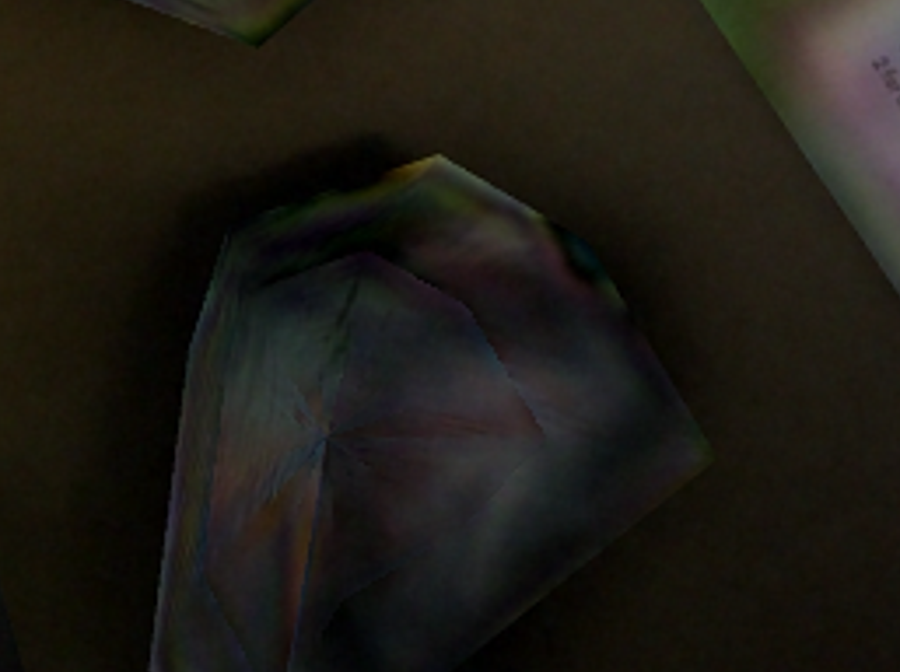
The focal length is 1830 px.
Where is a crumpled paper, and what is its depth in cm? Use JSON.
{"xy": [393, 414], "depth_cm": 15.5}
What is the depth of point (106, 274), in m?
0.167
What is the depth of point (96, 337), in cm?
16.8
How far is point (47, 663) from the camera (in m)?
0.173
